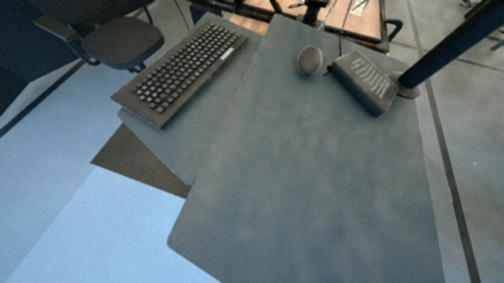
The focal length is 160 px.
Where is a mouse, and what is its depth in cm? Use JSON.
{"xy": [308, 60], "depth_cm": 39.9}
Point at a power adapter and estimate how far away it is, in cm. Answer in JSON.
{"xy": [376, 100], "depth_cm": 36.3}
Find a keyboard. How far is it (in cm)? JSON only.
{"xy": [159, 84], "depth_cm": 45.5}
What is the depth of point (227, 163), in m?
0.310
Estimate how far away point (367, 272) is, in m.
0.253
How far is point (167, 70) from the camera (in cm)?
48.7
